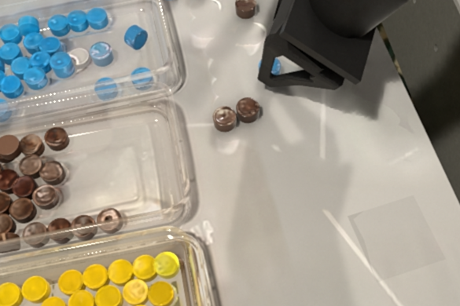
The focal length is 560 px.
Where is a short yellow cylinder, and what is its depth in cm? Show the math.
Pixel: (97, 271)
Endpoints: (88, 266), (102, 287)
Size in the image = √((102 − 88)² + (287 − 266)²) = 25 px
Actual size ≈ 1.9 cm
Distance = focal length × actual size ÷ size in the image = 560 × 1.9 ÷ 25 = 42.6 cm
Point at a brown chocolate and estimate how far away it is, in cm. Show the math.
Pixel: (42, 199)
Endpoints: (37, 187), (55, 206)
Size in the image = √((55 − 37)² + (206 − 187)²) = 26 px
Actual size ≈ 2.0 cm
Distance = focal length × actual size ÷ size in the image = 560 × 2.0 ÷ 26 = 43.1 cm
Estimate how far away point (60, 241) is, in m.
0.427
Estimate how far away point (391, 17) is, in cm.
81.4
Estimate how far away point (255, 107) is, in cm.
47.0
